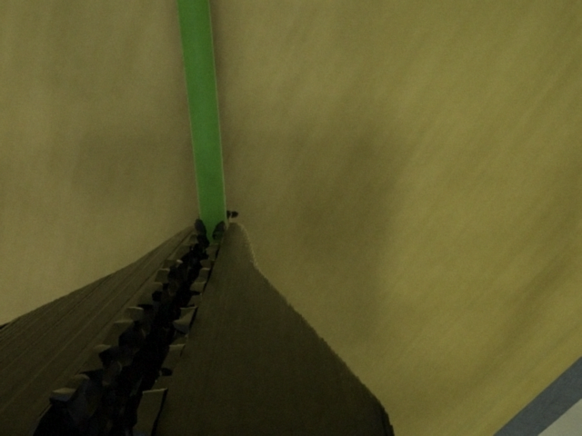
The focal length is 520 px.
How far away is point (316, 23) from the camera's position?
0.107 metres

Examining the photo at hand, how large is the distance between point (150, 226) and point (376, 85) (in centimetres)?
6.7

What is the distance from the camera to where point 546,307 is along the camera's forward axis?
6.07 inches

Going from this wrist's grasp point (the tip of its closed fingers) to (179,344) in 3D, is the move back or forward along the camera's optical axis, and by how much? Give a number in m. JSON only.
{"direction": "back", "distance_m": 0.063}

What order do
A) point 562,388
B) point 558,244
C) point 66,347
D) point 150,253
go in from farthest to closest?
point 562,388 > point 558,244 > point 150,253 > point 66,347

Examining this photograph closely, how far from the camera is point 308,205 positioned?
0.133m

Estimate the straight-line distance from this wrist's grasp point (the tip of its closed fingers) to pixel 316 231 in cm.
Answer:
2.9

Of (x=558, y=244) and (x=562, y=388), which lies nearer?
(x=558, y=244)

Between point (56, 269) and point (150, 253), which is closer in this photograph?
point (150, 253)

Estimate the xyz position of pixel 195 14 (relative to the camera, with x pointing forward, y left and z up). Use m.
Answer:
(0.083, 0.015, 0.033)

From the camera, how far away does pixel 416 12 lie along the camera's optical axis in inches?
4.20

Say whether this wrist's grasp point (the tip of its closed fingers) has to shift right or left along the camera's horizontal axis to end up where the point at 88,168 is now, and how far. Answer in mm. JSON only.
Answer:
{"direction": "left", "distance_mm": 33}

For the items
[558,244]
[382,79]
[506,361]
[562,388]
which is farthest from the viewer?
[562,388]

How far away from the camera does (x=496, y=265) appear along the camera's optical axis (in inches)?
5.70

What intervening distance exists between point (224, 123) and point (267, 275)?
4.7cm

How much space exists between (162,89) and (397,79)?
5.2 cm

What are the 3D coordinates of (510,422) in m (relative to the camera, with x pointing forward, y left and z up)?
(1.416, -0.602, -0.562)

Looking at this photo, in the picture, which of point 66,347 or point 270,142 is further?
point 270,142

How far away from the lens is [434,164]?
12.7 cm

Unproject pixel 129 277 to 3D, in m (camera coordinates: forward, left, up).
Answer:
(0.076, 0.024, -0.009)

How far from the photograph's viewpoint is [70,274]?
0.472 ft

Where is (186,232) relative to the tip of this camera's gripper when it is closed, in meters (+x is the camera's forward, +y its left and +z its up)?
(-0.016, 0.005, 0.003)

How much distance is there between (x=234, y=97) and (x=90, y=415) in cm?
8.2

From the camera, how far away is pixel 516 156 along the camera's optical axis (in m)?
0.126

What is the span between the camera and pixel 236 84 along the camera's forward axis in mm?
114

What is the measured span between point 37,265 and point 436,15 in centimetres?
11.9
